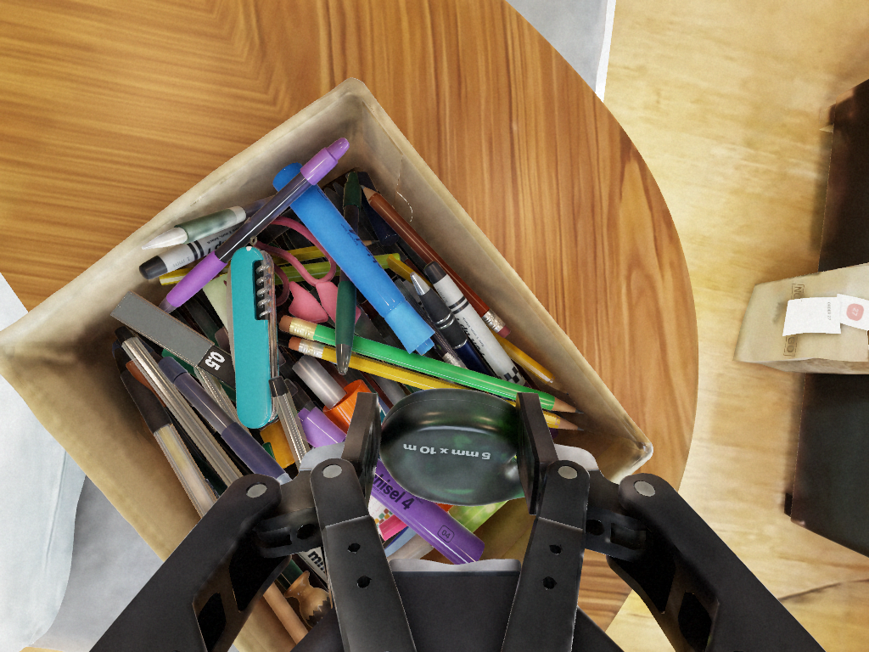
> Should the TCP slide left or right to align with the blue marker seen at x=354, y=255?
left
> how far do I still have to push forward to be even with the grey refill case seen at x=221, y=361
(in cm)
roughly 8.3 cm
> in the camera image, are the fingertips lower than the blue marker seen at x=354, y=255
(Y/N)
Y
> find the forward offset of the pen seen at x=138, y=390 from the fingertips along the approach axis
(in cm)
roughly 7.3 cm
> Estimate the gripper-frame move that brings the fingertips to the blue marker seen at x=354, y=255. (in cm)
left 4.7 cm, up 2.7 cm and forward 10.0 cm
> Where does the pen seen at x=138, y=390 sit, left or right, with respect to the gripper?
left
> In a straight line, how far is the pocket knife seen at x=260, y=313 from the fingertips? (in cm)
roughly 12.4 cm
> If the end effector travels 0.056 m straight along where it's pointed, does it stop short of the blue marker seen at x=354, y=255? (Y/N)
Y
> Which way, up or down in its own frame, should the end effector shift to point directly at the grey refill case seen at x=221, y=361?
down
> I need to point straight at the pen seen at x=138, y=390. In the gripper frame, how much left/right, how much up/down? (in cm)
left 16.0 cm and down 3.8 cm
